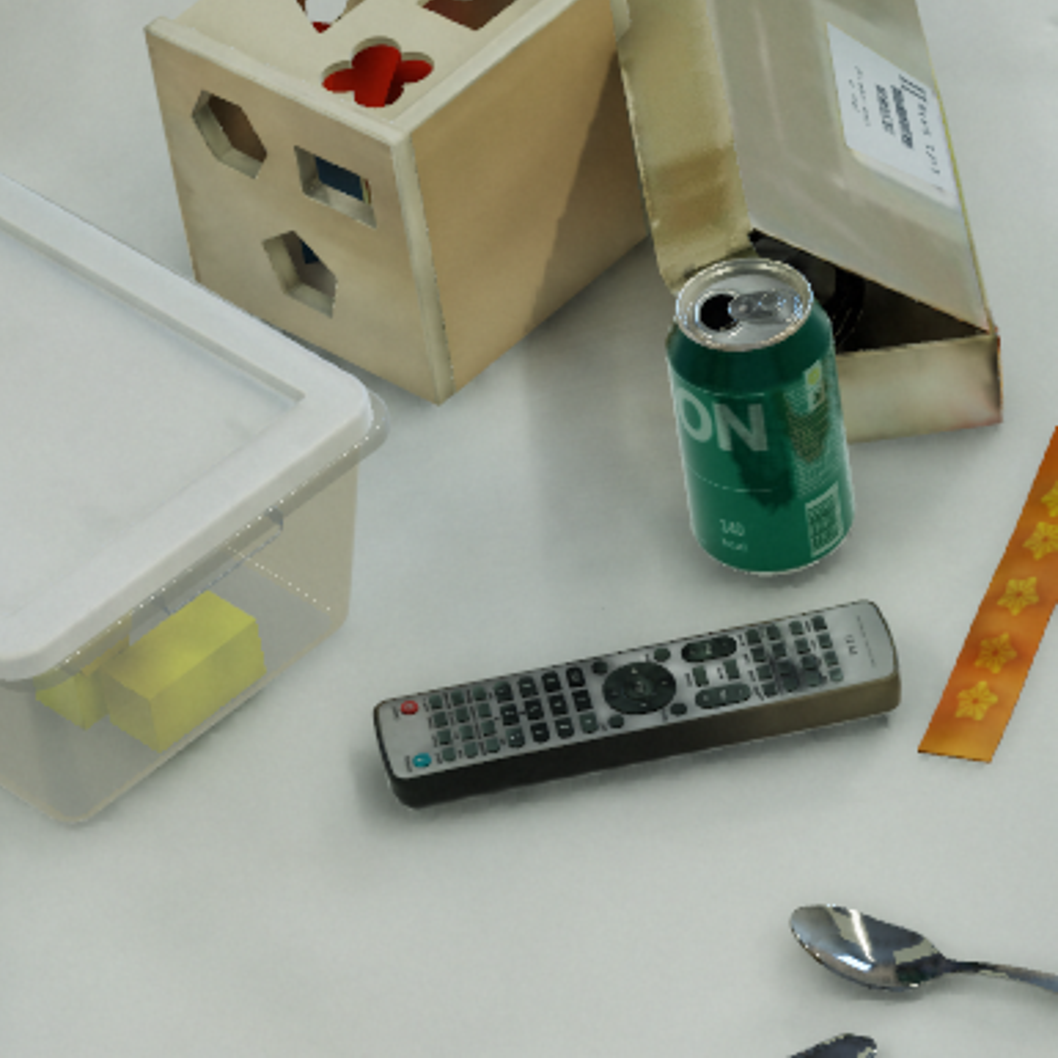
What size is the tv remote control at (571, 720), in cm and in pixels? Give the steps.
Physical span ~ 20.4 cm
Edge pixels: (382, 760), (898, 652)
Span in the image = sqrt((898 - 382)**2 + (760 - 652)**2) = 527 px
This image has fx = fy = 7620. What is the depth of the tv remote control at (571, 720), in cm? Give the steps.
Distance = focal length * physical span / span in the image = 7620 * 20.4 / 527 = 295.0 cm
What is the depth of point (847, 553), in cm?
302.8
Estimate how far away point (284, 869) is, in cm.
294.4
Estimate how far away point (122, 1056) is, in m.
2.881
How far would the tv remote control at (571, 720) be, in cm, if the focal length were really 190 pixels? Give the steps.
Distance = focal length * physical span / span in the image = 190 * 20.4 / 527 = 7.4 cm
